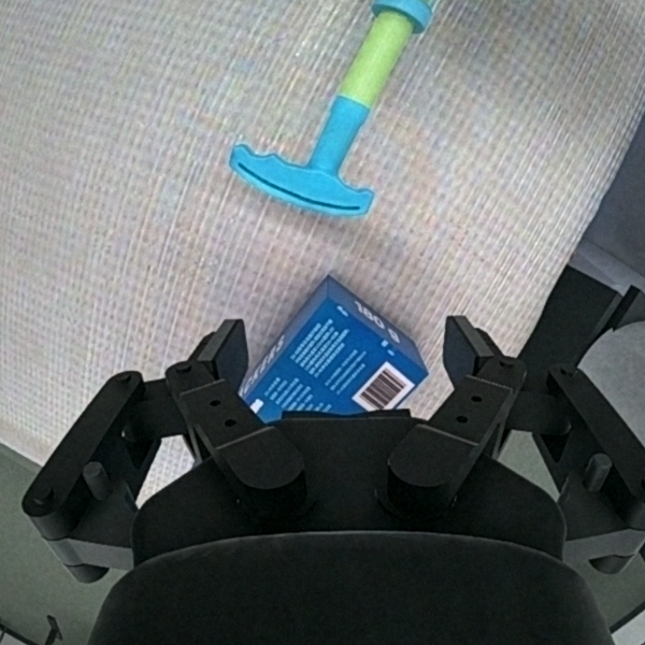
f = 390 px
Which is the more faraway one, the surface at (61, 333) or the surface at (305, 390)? I think the surface at (61, 333).
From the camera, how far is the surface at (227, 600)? Looks like 25 mm.
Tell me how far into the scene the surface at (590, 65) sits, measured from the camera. The camera is 230 mm from the surface at (590, 65).
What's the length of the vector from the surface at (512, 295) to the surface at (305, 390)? roughly 193 mm
